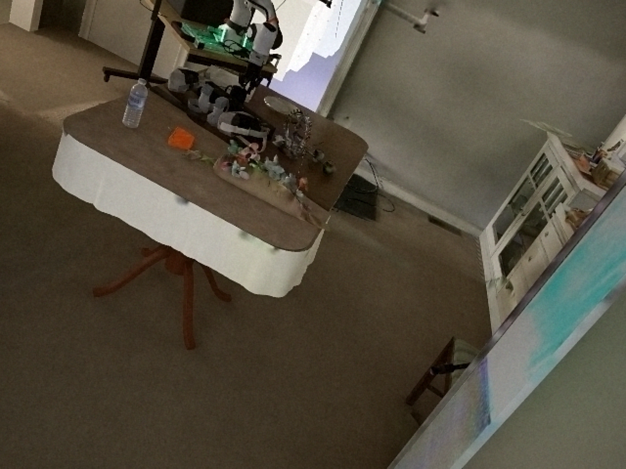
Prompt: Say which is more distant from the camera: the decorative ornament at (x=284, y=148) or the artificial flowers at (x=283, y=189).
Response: the decorative ornament

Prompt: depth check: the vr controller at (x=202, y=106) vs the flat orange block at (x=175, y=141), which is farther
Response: the vr controller

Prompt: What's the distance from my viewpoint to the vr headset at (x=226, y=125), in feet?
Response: about 8.2 ft

